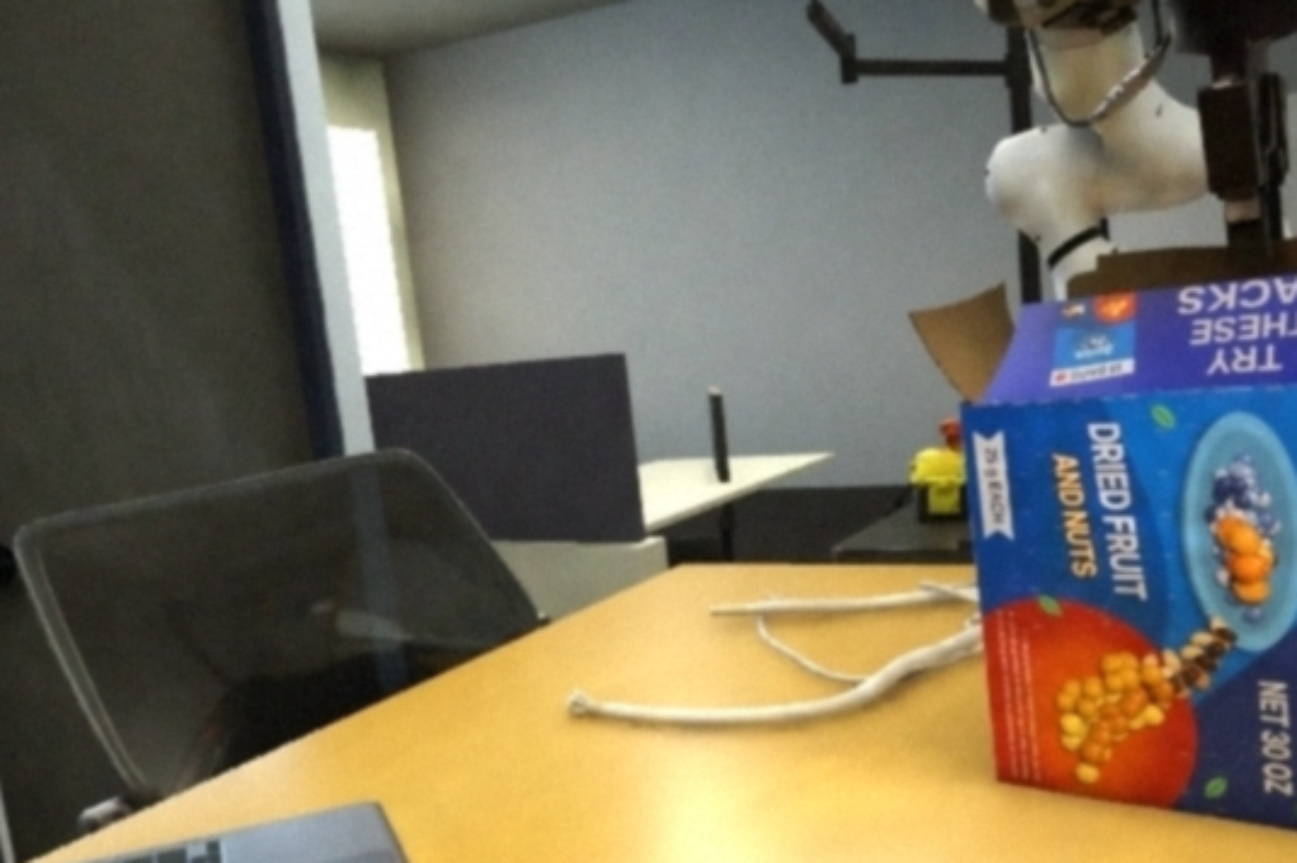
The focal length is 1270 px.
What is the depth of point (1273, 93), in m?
0.741
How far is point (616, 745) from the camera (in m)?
0.897
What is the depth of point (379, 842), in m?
0.743
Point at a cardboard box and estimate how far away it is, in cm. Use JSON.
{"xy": [1203, 449], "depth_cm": 64.9}
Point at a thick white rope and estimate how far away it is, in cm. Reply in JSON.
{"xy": [910, 660], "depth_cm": 96.7}
